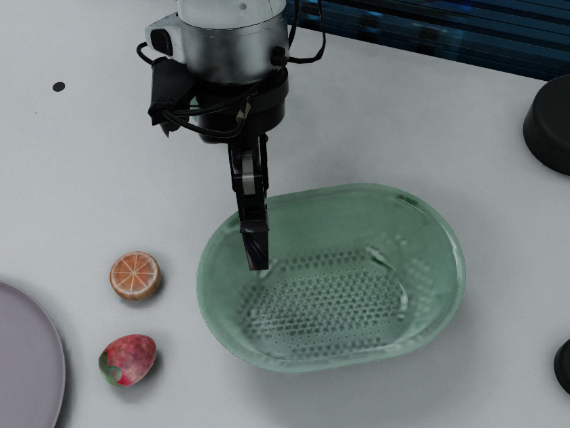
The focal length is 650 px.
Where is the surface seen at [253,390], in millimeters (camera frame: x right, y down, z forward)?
(-32, 184, 675)

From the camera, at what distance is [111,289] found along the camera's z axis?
2.411 ft

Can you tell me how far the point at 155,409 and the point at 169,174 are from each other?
0.29 meters

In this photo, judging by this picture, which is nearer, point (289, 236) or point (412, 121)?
point (289, 236)

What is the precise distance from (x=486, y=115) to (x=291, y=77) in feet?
0.85

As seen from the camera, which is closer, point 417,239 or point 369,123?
point 417,239

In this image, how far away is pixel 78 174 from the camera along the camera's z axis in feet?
2.66

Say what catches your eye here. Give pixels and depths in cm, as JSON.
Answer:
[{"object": "orange slice", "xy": [140, 266], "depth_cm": 72.5}, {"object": "green colander", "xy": [327, 265], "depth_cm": 73.8}, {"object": "red strawberry", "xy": [119, 360], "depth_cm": 64.5}]

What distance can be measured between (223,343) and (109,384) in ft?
0.54

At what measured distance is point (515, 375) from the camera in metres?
0.68

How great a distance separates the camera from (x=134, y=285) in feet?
2.34

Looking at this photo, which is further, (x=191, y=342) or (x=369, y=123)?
(x=369, y=123)

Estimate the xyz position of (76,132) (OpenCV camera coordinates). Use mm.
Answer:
(-273, -106, 844)

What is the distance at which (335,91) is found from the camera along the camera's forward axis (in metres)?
0.86

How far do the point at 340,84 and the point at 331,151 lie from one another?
0.356 ft

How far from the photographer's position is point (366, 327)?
70.2 cm

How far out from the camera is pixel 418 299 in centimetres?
70.3

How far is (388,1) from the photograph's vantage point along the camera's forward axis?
2.947 feet
